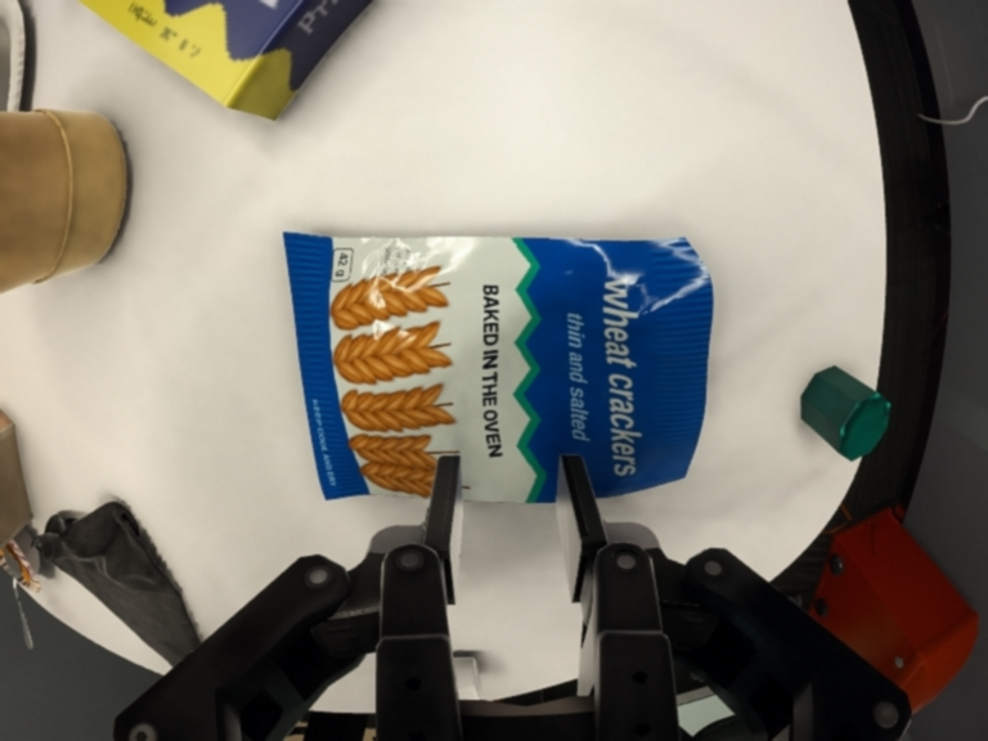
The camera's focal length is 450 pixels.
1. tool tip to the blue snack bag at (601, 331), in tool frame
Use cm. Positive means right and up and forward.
[3, 3, 4]
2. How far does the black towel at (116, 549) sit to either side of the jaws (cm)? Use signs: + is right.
-30
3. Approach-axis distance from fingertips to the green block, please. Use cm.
4
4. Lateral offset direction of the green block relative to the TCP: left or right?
right
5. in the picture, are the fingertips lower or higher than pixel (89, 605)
higher
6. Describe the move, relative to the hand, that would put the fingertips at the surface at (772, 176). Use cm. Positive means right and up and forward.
[13, 10, 8]
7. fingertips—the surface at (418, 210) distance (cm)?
12
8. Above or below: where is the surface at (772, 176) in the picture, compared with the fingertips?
above
